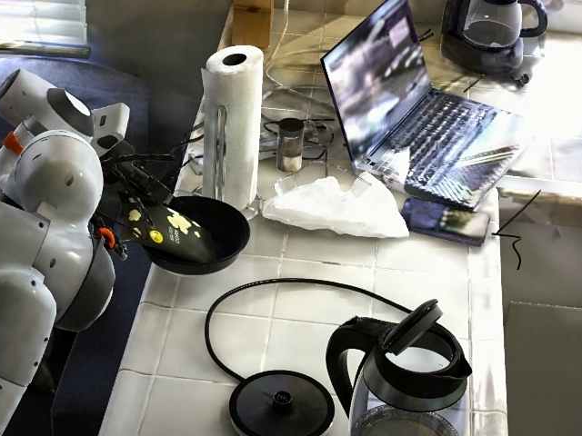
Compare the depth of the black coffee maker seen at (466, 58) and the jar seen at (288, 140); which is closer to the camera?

jar

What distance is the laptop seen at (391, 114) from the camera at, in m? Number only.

2.42

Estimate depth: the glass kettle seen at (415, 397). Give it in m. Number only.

1.62

